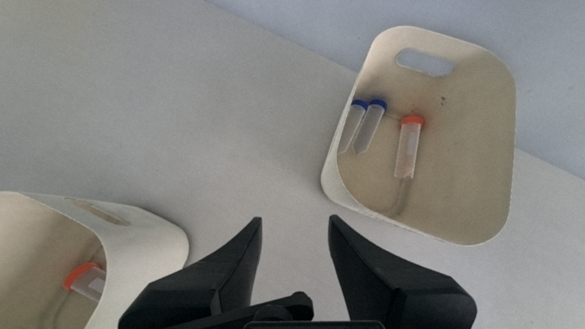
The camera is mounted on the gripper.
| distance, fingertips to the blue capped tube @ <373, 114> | 28.3 centimetres |
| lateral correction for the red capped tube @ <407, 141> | right |
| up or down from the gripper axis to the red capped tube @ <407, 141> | up |
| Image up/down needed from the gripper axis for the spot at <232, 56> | up |
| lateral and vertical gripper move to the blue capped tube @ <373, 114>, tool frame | right by 15.1 centimetres, up by 8.4 centimetres |
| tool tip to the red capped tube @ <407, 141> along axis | 20.3 centimetres |
